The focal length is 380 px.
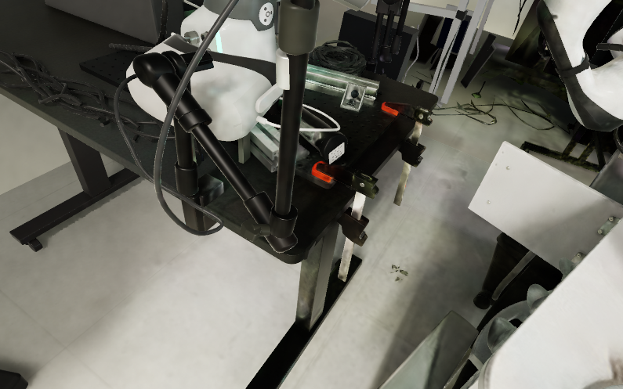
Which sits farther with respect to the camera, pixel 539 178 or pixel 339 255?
pixel 339 255

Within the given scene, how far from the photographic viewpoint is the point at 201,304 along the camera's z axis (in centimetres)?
125.8

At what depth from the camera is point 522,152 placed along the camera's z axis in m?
0.687

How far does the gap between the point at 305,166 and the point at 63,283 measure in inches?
42.55

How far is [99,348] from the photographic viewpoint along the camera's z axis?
113.0 centimetres

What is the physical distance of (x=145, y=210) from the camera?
152.3 cm

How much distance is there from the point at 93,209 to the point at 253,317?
78.3 centimetres

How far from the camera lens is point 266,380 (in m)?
1.017

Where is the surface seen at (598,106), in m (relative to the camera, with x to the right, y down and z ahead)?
(0.443, -0.136, 0.552)

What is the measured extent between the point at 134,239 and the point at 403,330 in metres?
1.013

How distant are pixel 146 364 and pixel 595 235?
1152 mm

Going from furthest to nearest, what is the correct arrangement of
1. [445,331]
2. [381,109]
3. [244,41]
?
[381,109], [244,41], [445,331]

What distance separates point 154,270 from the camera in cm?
133.3

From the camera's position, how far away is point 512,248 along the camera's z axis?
3.922ft

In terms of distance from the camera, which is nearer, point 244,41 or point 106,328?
point 244,41

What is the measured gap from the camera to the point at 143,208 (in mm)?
1531

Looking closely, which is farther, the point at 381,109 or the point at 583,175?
the point at 583,175

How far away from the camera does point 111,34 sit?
3.083 feet

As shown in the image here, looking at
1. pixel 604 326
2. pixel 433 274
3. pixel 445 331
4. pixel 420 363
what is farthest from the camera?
pixel 433 274

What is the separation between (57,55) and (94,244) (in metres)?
0.768

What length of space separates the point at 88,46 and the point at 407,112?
734 mm

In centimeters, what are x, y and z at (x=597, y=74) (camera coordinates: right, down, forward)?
(44.5, -18.6, 55.4)

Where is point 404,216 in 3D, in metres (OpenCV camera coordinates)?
(0.417, 0.097, 1.650)
